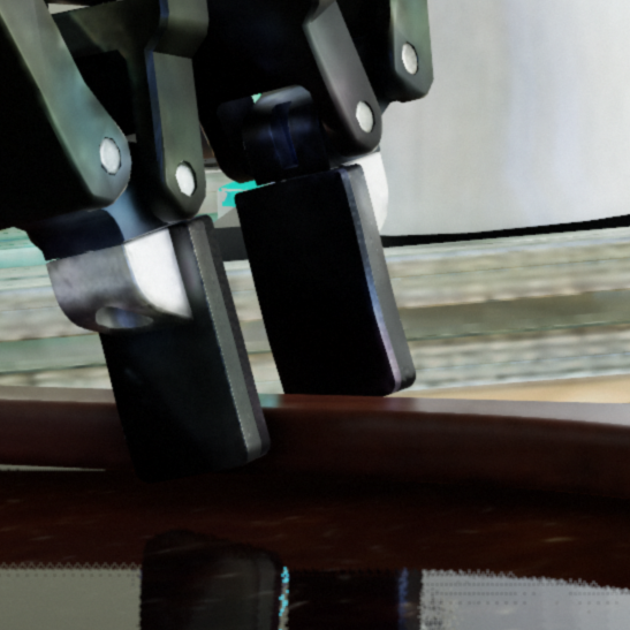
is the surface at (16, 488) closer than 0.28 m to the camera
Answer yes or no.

no

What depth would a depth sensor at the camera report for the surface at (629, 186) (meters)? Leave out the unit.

1.011

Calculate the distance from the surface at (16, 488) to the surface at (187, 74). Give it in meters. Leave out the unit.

0.081

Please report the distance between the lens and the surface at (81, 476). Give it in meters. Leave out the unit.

0.620

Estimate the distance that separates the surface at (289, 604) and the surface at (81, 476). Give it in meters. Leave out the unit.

0.108

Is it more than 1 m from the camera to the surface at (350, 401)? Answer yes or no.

no

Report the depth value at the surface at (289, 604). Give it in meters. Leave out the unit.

0.518

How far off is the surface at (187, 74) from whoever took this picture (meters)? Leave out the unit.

0.575

